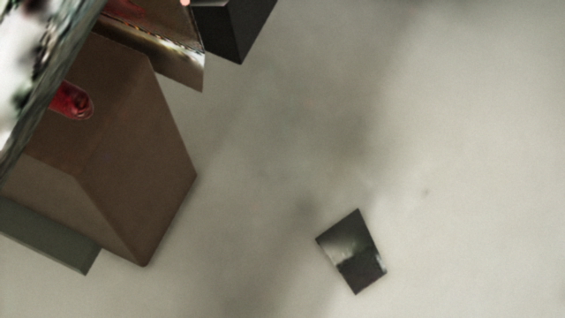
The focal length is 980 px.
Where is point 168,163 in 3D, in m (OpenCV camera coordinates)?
(-0.149, 0.006, 1.286)

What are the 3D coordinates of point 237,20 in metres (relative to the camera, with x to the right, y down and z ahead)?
(-0.063, -0.196, 1.392)

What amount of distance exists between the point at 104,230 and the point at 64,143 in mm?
226

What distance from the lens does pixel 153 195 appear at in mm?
1282

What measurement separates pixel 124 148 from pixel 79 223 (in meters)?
0.208

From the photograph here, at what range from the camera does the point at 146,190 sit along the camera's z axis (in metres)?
1.253

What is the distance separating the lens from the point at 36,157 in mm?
1056

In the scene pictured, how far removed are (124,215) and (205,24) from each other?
33.9 centimetres

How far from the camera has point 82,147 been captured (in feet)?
3.451

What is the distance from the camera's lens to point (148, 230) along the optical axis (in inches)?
51.97

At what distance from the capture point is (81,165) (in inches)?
41.22

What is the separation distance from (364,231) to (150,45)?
1.405 feet

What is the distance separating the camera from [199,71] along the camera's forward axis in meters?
1.124

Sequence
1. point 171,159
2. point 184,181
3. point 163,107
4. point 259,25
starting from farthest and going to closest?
1. point 259,25
2. point 184,181
3. point 171,159
4. point 163,107

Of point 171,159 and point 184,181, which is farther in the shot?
point 184,181

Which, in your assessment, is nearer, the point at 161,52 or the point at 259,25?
the point at 161,52

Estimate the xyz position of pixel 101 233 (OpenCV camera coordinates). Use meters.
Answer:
(-0.235, 0.097, 1.281)

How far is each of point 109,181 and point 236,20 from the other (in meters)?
0.363

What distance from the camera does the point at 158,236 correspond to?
1.368m

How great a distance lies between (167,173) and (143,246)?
0.360 feet

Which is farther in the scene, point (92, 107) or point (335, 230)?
point (335, 230)

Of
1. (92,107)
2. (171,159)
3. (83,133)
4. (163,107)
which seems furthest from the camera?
(171,159)

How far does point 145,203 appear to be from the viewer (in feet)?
4.154
